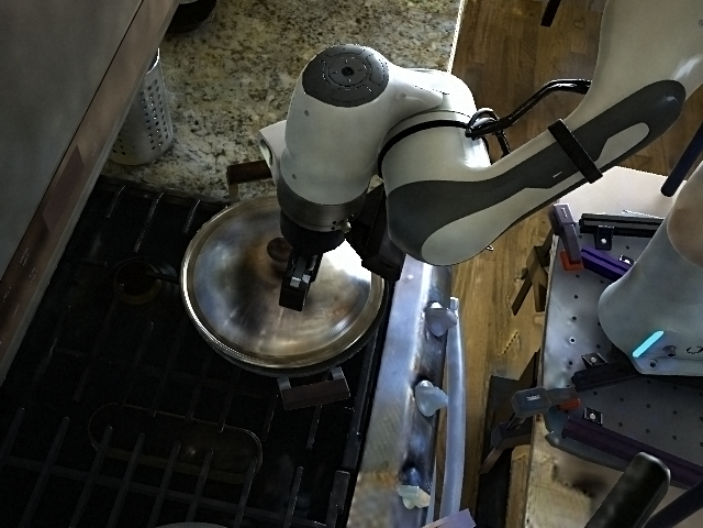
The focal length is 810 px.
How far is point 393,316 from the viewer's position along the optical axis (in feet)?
3.79

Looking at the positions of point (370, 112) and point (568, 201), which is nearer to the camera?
point (370, 112)

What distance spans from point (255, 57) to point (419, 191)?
862 millimetres

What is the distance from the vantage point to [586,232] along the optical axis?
1367 mm

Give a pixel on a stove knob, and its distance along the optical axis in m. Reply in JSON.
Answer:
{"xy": [432, 399], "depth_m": 1.097}

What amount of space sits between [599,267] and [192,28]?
81.7cm

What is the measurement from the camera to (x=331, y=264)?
3.466ft

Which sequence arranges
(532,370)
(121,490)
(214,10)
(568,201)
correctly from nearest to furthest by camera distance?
(121,490), (568,201), (214,10), (532,370)

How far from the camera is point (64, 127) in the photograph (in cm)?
51.0

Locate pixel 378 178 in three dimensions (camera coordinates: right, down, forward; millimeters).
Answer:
(43, -137, 1312)

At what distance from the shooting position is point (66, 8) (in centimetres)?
48.1

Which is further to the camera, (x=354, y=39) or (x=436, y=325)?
(x=354, y=39)

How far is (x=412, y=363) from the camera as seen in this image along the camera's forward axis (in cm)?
111.6

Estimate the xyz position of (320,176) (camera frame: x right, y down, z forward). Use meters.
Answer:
(-0.028, -0.077, 0.721)

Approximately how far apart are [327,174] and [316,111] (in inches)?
2.71

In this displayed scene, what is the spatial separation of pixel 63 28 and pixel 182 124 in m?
0.88

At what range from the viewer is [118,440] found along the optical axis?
1044 mm

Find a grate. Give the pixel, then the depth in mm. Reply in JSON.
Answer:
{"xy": [123, 190], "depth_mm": 1235}

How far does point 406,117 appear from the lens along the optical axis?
705 mm
